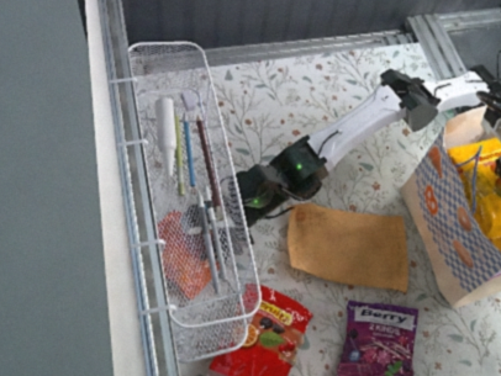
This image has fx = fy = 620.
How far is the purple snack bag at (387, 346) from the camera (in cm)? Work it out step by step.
Actual size ≈ 12.3 cm
Endpoints: (344, 340), (413, 351)
Apparent size = √((413 - 344)² + (351 - 340)²) = 70 px
Depth = focal length × actual size / apparent size = 620 × 12.3 / 70 = 108.9 cm
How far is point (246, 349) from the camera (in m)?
1.023
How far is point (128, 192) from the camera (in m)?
0.708
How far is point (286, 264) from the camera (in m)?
1.185
